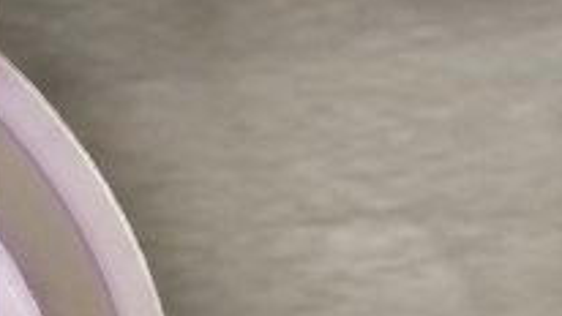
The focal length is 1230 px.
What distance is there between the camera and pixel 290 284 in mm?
210

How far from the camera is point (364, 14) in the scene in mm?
199

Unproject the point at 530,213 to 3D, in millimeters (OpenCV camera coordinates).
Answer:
(41, 9, 211)

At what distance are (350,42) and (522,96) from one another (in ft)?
0.097

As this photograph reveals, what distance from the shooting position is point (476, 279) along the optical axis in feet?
0.700

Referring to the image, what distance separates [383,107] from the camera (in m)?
0.203

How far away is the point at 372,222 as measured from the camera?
209 millimetres

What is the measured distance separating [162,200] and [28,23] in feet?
0.120

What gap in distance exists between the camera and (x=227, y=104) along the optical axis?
20.1 cm

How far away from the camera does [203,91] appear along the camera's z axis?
0.655 ft

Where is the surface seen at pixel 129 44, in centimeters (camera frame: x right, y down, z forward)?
(-2.4, -1.8, 19.6)

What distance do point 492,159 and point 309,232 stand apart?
0.105 ft

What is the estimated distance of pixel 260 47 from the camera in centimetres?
19.9

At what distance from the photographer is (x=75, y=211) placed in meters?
0.169

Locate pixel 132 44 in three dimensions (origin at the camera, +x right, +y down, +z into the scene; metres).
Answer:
(-0.024, -0.018, 0.196)

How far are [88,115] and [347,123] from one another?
42 mm
